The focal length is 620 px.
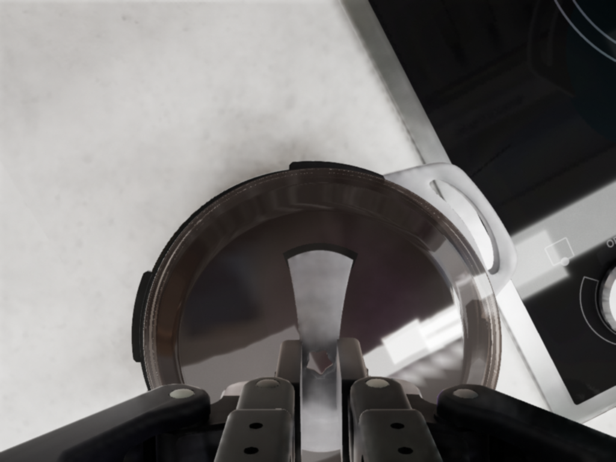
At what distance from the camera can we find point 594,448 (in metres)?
0.108

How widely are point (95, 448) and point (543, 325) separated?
22.6 cm

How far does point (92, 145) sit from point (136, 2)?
0.065m

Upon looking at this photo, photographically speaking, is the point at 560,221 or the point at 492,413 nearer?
the point at 492,413

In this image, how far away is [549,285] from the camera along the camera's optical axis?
282 millimetres

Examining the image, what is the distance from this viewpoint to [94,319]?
28.6 centimetres

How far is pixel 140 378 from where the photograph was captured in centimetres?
29.0

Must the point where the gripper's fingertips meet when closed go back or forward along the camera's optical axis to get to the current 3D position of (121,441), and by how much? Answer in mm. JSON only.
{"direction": "back", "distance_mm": 69}

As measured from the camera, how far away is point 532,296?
28.2cm

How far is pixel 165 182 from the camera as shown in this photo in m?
0.278

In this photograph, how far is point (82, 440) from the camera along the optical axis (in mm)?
112

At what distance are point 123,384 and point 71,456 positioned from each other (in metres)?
0.190

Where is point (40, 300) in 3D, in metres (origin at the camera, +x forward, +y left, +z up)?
(0.284, 0.122, -0.032)

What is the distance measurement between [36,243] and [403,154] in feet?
0.556

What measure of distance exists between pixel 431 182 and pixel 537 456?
0.576 feet

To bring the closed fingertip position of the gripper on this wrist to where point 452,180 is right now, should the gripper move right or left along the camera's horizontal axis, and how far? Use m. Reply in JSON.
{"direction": "right", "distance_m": 0.044}

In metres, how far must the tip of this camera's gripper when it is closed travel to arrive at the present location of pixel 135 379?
0.137

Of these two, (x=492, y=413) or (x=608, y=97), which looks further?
(x=608, y=97)

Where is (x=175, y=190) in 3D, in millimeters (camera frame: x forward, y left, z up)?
(278, 59, 18)

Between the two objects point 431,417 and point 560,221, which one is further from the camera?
point 560,221

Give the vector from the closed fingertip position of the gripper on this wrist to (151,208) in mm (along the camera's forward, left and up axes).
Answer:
(94, 73, 52)

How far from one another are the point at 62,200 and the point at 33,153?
0.94 inches

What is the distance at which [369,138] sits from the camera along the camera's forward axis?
0.907 ft

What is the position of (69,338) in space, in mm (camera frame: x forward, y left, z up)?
(287, 110, -49)

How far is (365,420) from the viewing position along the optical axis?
4.43 inches
